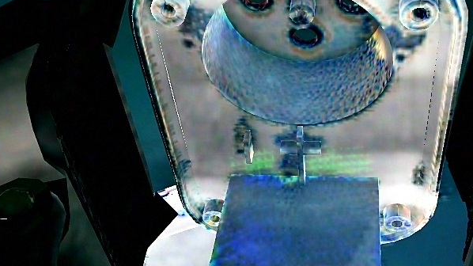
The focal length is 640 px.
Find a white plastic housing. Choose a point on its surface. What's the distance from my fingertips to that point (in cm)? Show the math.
Where the fingertips would meet: at (300, 43), depth: about 13.3 cm
White plastic housing: at (376, 68), depth: about 12.3 cm
Forward = object depth - fingertip depth = 12.3 - 13.3 = -1.0 cm
Right of the fingertips: about 1.5 cm
Down from the fingertips: about 0.5 cm
Straight-line distance = sqrt(forward^2 + right^2 + down^2) = sqrt((-1.0)^2 + 1.5^2 + 0.5^2) = 1.9 cm
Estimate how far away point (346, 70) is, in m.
0.131
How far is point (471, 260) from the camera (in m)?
0.094
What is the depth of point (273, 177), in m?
0.136
